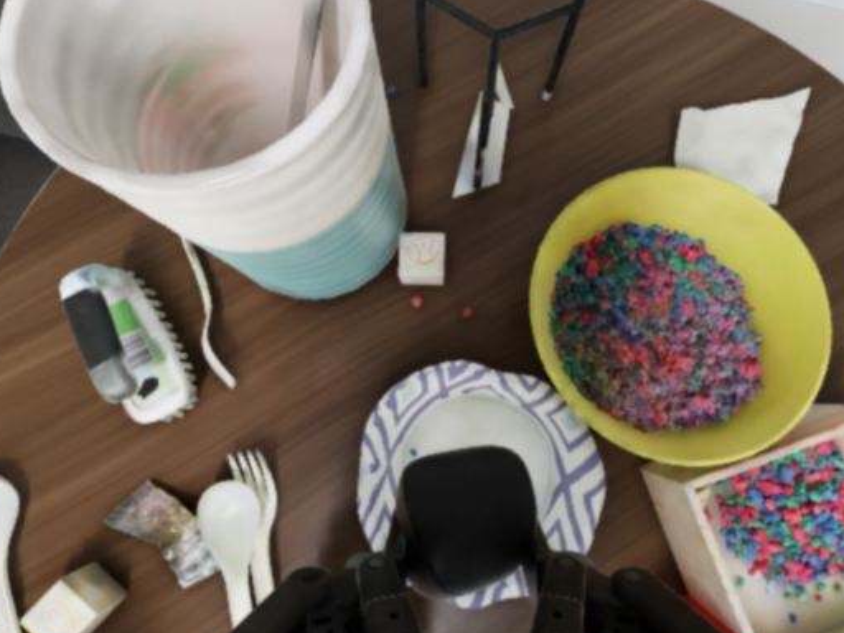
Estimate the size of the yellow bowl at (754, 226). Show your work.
Actual span: about 17.7 cm
Edge pixels: (568, 205), (792, 428)
Span in the image = sqrt((792 - 568)^2 + (428 - 205)^2) = 316 px
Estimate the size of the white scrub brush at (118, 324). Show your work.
Actual span: about 10.5 cm
Edge pixels: (90, 265), (165, 420)
Span in the image = sqrt((165 - 90)^2 + (420 - 265)^2) = 172 px
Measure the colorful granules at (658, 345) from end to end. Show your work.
Actual span: about 13.9 cm
Edge pixels: (623, 222), (682, 428)
Span in the image = sqrt((682 - 623)^2 + (428 - 222)^2) = 214 px
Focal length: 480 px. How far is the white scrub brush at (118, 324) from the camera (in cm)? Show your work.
Depth = focal length * actual span / span in the image = 480 * 10.5 / 172 = 29.3 cm
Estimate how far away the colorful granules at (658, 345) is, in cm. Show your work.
Depth = focal length * actual span / span in the image = 480 * 13.9 / 214 = 31.2 cm
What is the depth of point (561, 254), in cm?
31.5
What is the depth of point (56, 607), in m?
0.275
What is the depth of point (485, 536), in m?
0.163
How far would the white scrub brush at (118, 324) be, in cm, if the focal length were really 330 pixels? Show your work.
Depth = focal length * actual span / span in the image = 330 * 10.5 / 172 = 20.1 cm
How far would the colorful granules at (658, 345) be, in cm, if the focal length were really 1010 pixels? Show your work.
Depth = focal length * actual span / span in the image = 1010 * 13.9 / 214 = 65.6 cm
